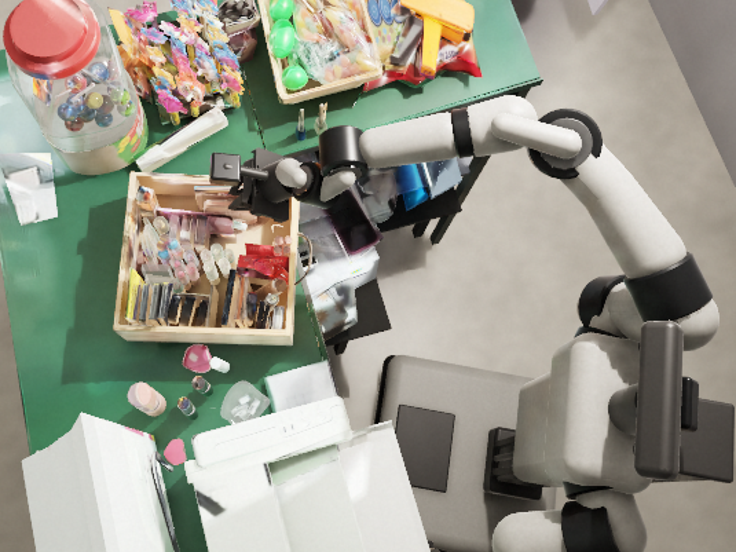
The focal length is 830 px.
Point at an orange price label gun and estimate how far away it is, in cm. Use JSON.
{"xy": [417, 0], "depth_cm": 145.5}
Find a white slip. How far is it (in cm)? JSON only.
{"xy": [40, 196], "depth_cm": 141.7}
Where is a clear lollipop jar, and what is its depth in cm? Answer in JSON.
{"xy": [102, 81], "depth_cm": 117.8}
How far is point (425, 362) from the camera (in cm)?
222.8
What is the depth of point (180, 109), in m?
1.362
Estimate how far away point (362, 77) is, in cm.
139.0
